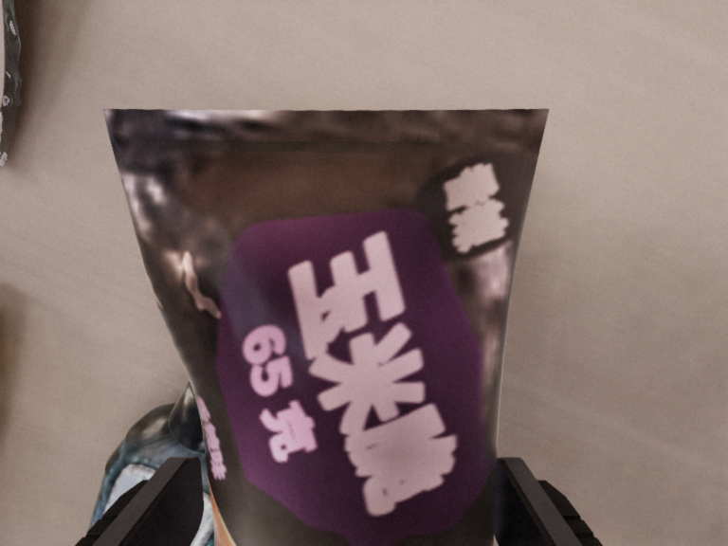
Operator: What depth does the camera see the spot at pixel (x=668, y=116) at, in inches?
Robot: Its depth is about 6.0 in.
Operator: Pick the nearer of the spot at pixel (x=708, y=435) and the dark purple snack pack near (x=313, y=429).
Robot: The dark purple snack pack near (x=313, y=429) is the nearer one.
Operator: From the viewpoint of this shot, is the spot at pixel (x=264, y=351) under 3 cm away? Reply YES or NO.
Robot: NO
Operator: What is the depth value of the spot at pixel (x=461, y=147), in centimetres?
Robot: Its depth is about 7.2 cm.
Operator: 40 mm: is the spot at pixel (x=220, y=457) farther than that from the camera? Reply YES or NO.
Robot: YES
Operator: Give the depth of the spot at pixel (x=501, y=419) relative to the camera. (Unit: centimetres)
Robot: Its depth is about 17.5 cm.
